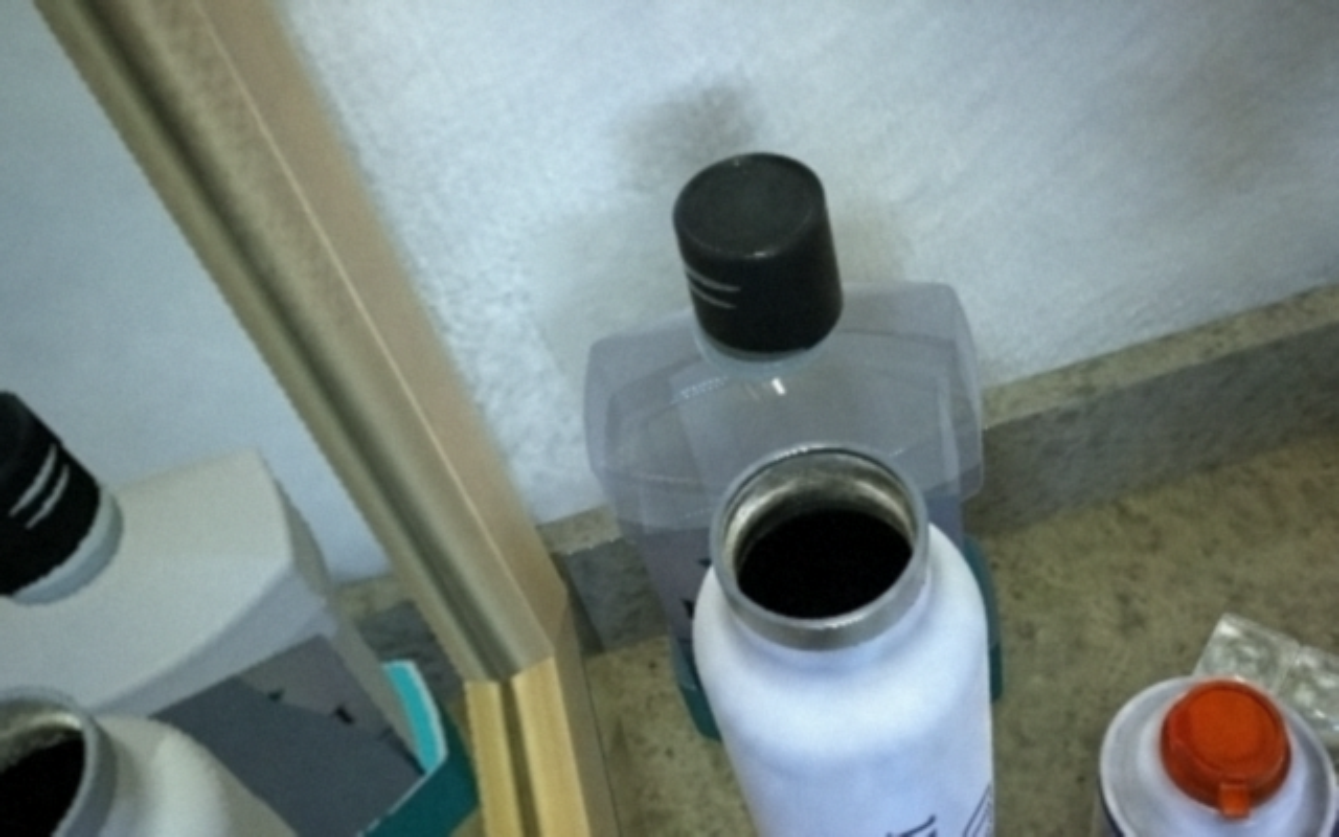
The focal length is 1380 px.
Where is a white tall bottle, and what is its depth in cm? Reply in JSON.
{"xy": [875, 668], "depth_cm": 31.5}
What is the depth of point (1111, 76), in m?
0.44
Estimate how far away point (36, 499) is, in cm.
16.4
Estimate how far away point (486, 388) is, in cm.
48.4
